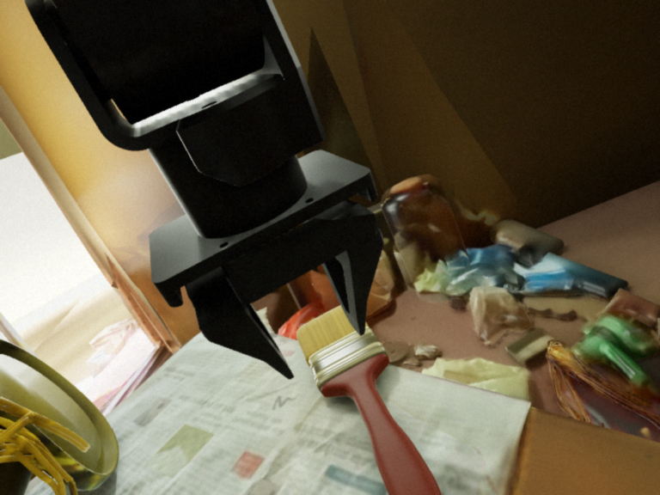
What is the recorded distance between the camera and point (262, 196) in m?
0.164

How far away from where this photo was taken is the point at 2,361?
0.314 meters

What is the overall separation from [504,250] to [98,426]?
1622 mm

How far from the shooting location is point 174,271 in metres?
0.160

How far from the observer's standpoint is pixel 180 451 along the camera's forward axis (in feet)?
0.999

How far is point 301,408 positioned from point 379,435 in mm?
83

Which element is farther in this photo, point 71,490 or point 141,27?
point 71,490

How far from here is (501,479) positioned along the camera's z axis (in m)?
0.185

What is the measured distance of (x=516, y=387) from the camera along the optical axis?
3.648 feet

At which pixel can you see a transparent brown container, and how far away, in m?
[424,247], 1.646 m

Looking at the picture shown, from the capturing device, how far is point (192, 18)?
133 mm

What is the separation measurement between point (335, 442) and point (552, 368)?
107.5cm

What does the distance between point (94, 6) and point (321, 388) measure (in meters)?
0.241

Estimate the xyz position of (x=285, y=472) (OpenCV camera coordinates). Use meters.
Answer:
(-0.026, 0.134, 0.243)

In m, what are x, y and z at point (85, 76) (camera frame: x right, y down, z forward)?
(-0.081, -0.057, 0.135)

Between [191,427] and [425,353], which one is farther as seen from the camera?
[425,353]

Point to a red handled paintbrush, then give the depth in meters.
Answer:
(347,369), 0.283 meters

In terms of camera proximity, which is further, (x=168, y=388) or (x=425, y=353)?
(x=425, y=353)

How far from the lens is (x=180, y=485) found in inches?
10.64
